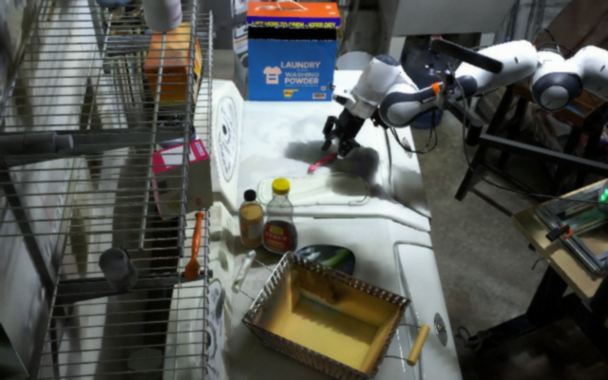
<question>How far is the blue box seen at (302, 41) from the wicker basket seen at (365, 320) (metres)? Reply in plain English.</question>
<answer>~0.89 m</answer>
<question>How far is point (563, 375) from point (298, 144) (metres)? Reply in plain English.</question>
<answer>~1.40 m</answer>
<question>How far is point (209, 89) from point (237, 245) (metres)? Reply in plain English.</question>
<answer>~0.42 m</answer>
<question>How far is point (13, 1) from point (303, 130) (metres)? Reply in plain English.</question>
<answer>~1.05 m</answer>
<question>What's the distance from my viewpoint to the blue box seen at (302, 41) (metres)? Reply in plain English.</question>
<answer>Around 2.05 m.</answer>
